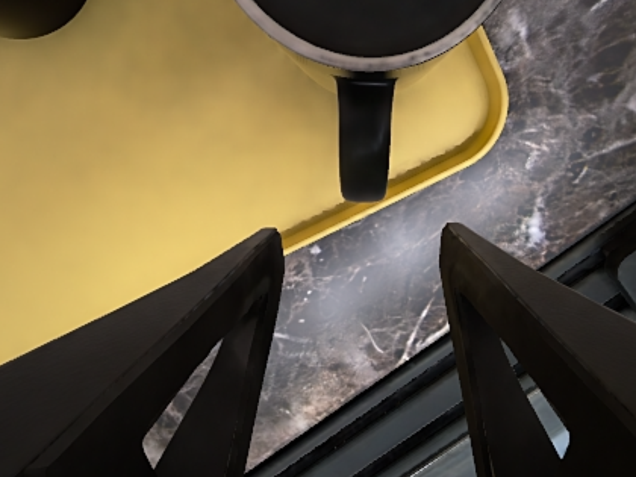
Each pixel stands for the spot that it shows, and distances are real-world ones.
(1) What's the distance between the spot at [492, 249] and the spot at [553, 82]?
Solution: 148 mm
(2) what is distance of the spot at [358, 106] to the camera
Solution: 92 mm
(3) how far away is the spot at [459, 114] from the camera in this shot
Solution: 163 mm
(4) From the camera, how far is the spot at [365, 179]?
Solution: 104 mm
